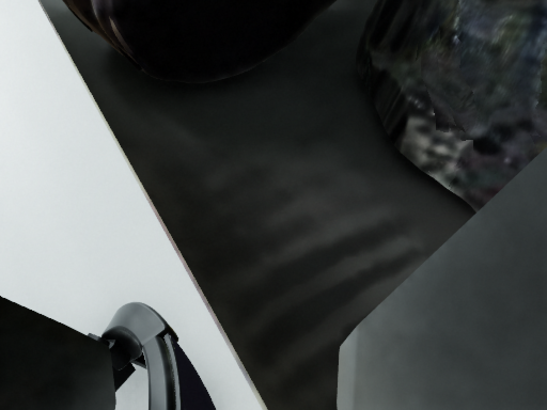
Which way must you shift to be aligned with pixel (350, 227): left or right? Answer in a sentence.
The lateral correction needed for pixel (350, 227) is to the right.
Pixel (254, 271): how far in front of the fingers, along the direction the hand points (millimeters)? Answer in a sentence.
For the fingertips to be even with pixel (254, 271), the arm must advance 311 millimeters.
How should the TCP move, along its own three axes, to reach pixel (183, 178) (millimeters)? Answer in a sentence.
Move the gripper 84 millimeters left, 82 millimeters down and 422 millimeters forward.
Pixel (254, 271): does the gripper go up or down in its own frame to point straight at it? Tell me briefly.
You'd move down.
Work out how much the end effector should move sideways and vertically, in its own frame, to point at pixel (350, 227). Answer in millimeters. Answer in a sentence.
It's 78 millimeters right and 110 millimeters down in the gripper's frame.
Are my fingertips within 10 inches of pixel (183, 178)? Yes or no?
No.
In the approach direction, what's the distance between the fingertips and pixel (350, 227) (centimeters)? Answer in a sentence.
Projected onto the approach axis, the distance from the fingertips to pixel (350, 227) comes to 35.8 centimeters.
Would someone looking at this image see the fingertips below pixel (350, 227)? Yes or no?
Yes.
